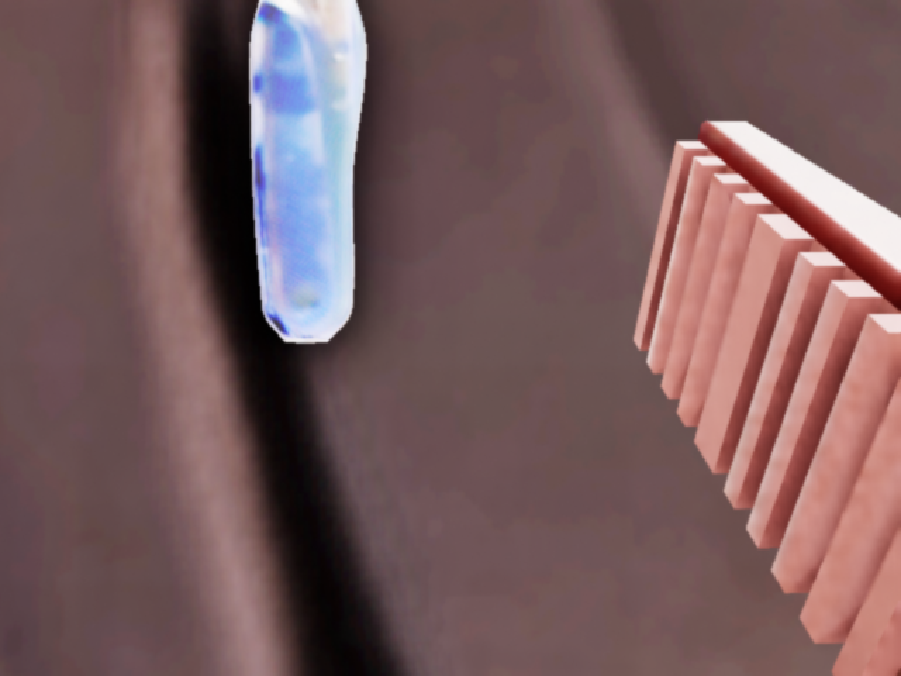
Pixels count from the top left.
Question: how much do i slide the jaws over and up or down so they're lined up on the surface at column 501, row 499
A: 1.6 inches to the right; 3.9 inches up
B: 1.6 inches to the left; 3.9 inches up
C: 1.6 inches to the right; 3.9 inches down
D: 1.6 inches to the left; 3.9 inches down
Answer: C

Question: In the gripper frame, what is the left/right and up/down move toward the surface at column 382, row 288?
A: 0.6 inches to the right; 2.4 inches up
B: 0.6 inches to the right; 2.4 inches down
Answer: B

Question: How far to go forward till I'm level with the blue thread snips?
A: 6.4 inches
B: 4.5 inches
Answer: B

Question: find the forward offset of the surface at column 382, row 288 from the fingertips along the approach axis
A: 8.3 inches
B: 2.9 inches
C: 4.1 inches
D: 5.8 inches
Answer: C

Question: Project the fingertip-to-surface at column 501, row 499 vector onto the approach axis: how long is it?
A: 7.1 inches
B: 1.8 inches
C: 2.9 inches
D: 4.5 inches
Answer: C

